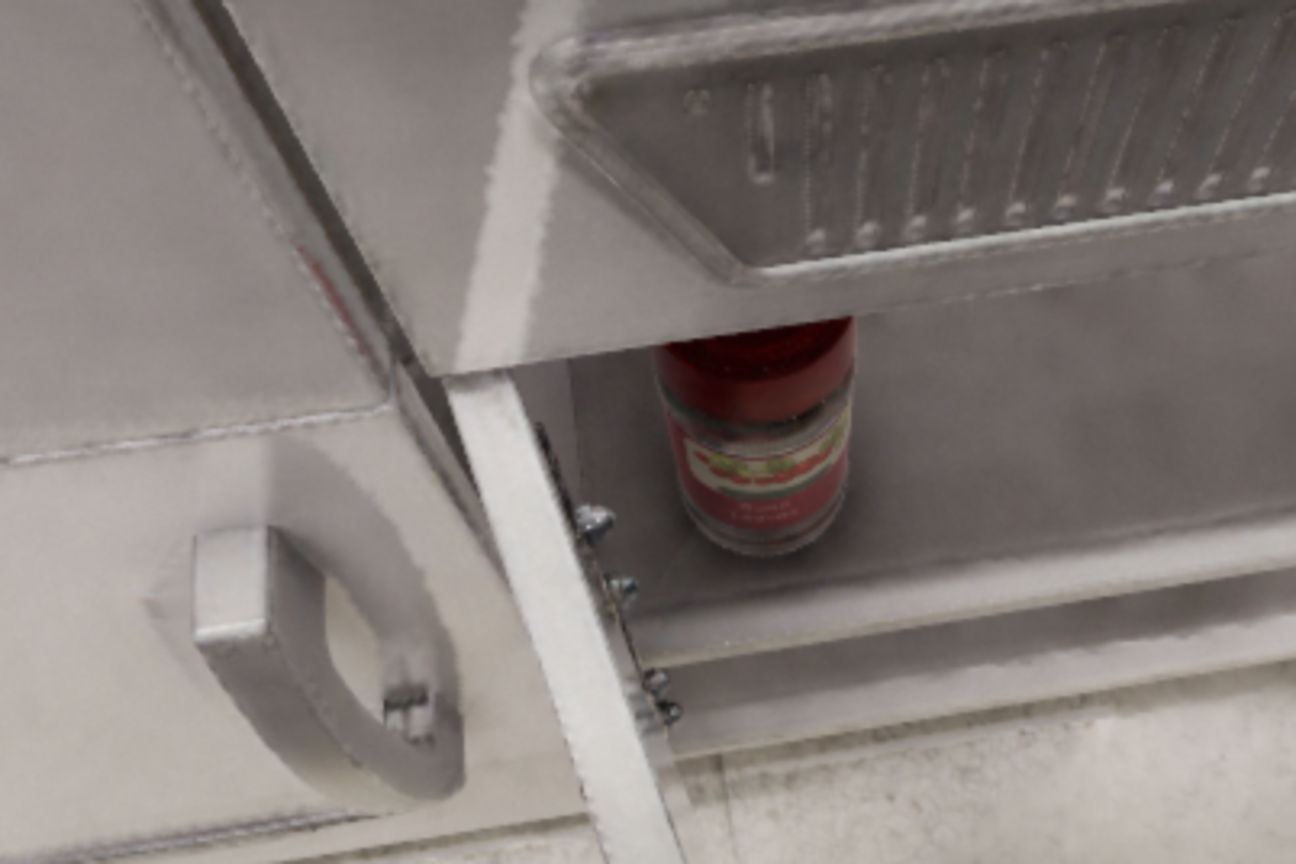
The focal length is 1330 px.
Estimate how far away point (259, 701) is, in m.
0.197
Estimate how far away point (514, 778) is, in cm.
36.0
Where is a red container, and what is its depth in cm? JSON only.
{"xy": [772, 491], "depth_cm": 29.0}
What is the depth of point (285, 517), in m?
0.191
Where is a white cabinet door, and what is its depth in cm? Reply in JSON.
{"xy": [572, 623], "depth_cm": 15.6}
